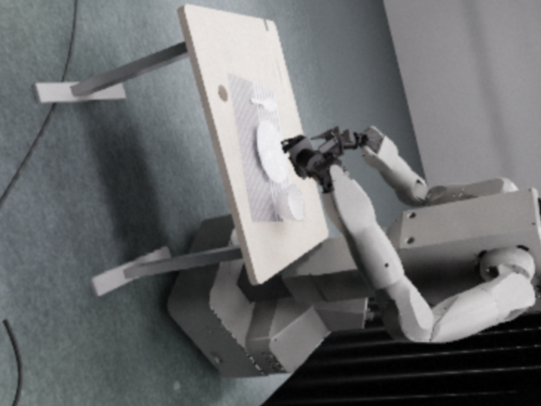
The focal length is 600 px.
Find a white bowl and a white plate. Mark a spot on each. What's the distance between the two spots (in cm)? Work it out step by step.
White bowl: pixel (295, 213), depth ~ 190.1 cm
White plate: pixel (280, 173), depth ~ 192.2 cm
Difference in the image plane ~ 13.7 cm
Depth difference = 192.2 - 190.1 = 2.1 cm
Distance = sqrt(difference in the image plane**2 + depth difference**2) = sqrt(13.7**2 + 2.1**2) = 13.9 cm
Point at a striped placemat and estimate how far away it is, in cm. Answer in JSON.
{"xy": [254, 115], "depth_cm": 186.5}
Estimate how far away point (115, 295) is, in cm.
207.0
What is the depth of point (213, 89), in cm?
167.4
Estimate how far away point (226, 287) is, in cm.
223.4
